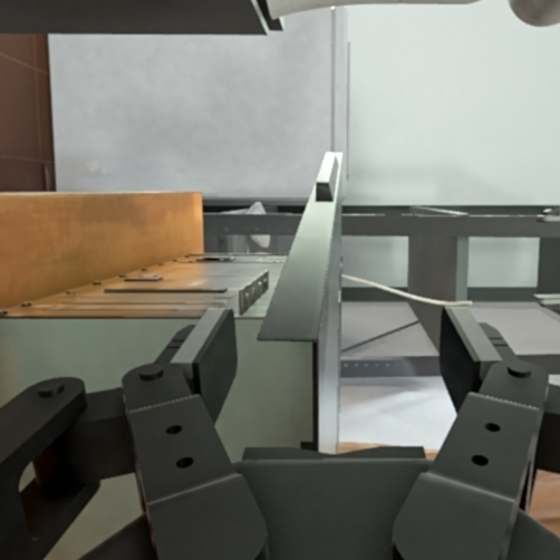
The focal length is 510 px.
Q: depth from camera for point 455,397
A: About 13.1 cm.
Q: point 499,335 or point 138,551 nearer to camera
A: point 138,551
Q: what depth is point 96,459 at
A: The camera is 11.1 cm from point 96,459.
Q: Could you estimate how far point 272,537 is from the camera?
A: It's roughly 7.1 cm from the lens.
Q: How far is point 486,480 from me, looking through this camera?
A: The camera is 6.8 cm from point 486,480.
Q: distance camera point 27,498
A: 11.1 cm, roughly.
